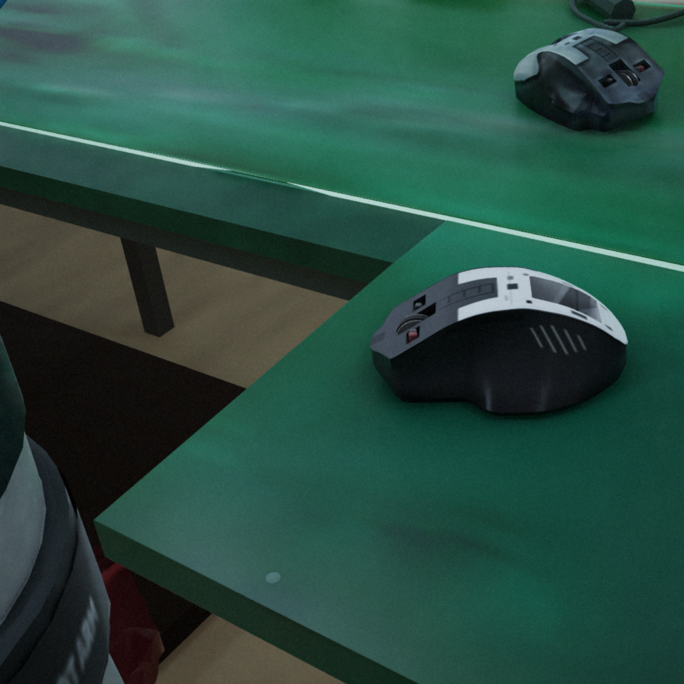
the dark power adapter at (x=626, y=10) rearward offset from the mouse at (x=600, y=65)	0.177 meters
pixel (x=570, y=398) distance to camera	0.490 meters
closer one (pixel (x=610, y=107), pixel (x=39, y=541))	pixel (x=39, y=541)
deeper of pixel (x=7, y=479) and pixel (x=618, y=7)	pixel (x=618, y=7)
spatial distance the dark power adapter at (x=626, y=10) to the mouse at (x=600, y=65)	0.208 meters
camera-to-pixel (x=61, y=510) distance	0.216 meters
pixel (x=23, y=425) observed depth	0.202 meters
